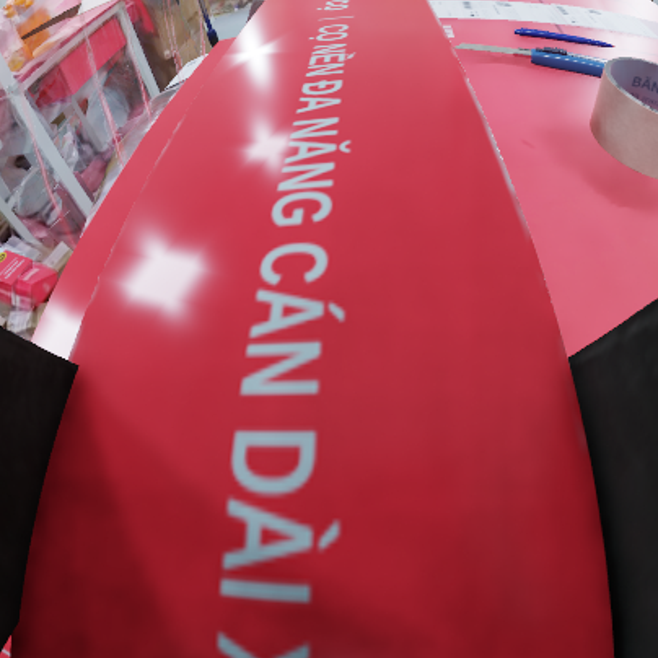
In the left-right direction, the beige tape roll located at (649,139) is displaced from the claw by 181 millimetres right.
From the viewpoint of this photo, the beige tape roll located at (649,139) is 214 millimetres away.
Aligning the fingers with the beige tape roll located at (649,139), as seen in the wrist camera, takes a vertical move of 66 millimetres up.
